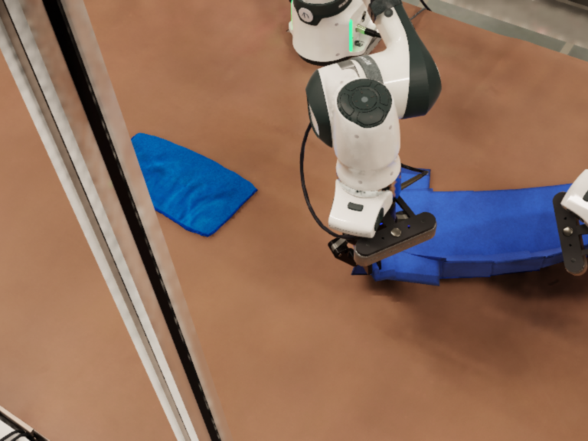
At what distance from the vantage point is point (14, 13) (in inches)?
19.08

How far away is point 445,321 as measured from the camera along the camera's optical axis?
1.534 metres

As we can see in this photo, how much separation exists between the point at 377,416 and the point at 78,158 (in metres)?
0.971

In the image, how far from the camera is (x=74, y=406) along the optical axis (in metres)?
1.500

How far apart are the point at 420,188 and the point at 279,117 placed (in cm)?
34.0

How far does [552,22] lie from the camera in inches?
11.36

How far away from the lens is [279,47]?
1989mm

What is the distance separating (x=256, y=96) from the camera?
1.905m

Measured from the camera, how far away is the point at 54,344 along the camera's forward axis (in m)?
1.577

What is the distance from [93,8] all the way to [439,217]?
3.257 ft

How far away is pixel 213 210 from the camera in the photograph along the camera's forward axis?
67.70 inches

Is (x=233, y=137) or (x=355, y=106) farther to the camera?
(x=233, y=137)

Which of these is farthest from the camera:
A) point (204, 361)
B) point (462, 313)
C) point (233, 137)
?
point (233, 137)

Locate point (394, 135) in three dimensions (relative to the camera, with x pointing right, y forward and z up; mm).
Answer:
(128, 1177, 107)

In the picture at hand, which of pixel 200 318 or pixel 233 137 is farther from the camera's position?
pixel 233 137

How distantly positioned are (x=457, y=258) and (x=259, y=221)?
36.5 cm

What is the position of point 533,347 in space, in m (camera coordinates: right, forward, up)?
(0.383, 1.490, -0.203)
